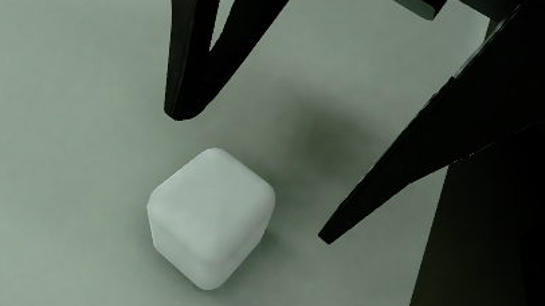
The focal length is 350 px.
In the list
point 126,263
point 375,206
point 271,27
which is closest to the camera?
point 375,206

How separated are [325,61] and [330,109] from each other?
4.4 cm

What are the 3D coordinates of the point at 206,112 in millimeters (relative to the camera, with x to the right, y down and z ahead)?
(-33, -21, 179)

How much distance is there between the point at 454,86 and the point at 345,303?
9.7cm

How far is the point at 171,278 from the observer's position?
0.128 m

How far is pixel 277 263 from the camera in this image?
0.138m

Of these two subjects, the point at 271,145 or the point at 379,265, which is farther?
the point at 271,145

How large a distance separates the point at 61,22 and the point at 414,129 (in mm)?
204

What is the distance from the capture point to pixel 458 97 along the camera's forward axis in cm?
6.8

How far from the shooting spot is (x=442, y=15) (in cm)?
29.7

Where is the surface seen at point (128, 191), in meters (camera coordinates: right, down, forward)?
(-0.059, 0.016, 0.145)

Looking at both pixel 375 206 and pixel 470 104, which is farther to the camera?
pixel 375 206

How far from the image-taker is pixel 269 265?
0.137 meters

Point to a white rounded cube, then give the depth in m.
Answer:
[200,236], 0.099 m

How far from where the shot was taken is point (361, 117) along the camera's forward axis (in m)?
0.200

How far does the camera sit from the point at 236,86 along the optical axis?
0.195 metres

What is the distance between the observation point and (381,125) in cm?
19.9
